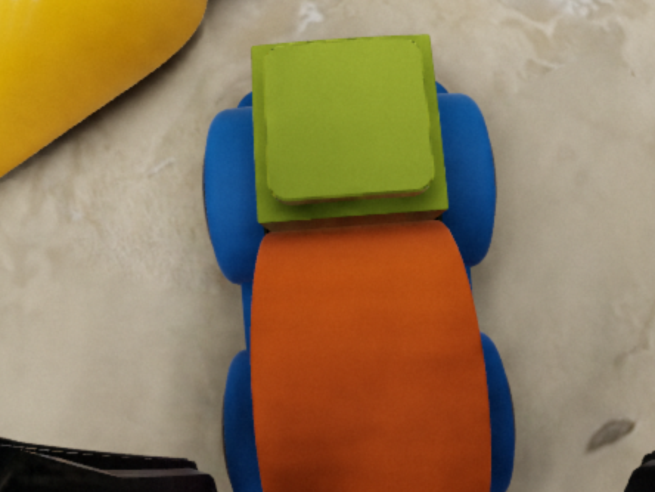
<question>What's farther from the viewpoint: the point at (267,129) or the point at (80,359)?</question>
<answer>point at (80,359)</answer>
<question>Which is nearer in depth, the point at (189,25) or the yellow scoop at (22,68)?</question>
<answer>yellow scoop at (22,68)</answer>
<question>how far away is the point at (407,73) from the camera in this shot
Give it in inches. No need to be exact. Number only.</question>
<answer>4</answer>
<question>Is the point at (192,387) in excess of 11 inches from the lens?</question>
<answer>No</answer>
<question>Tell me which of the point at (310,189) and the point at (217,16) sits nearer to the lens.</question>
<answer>point at (310,189)</answer>
